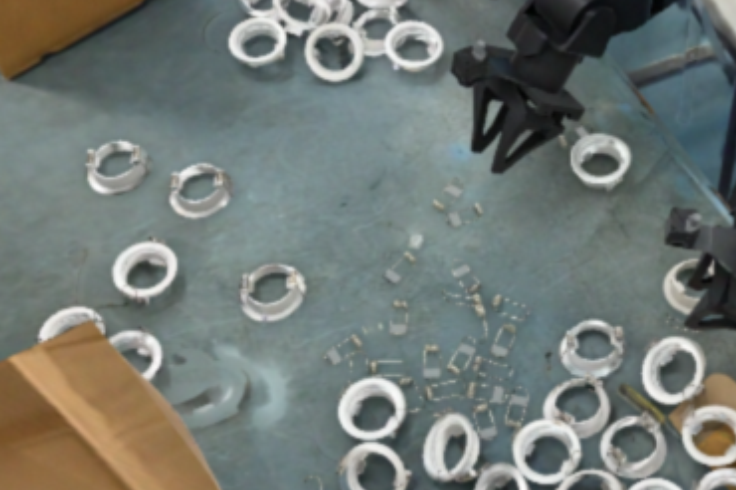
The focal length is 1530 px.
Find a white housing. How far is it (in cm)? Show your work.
Position in the image: (599, 417)
Opposite edges: (556, 388), (608, 419)
Apparent size = √((608 − 556)² + (419 − 388)²) = 61 px
Real size ≈ 5.7 cm
Distance = focal length × real size ÷ apparent size = 1530 × 5.7 ÷ 61 = 143.0 cm
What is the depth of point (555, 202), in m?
1.562
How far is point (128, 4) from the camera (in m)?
1.691
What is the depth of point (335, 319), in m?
1.489
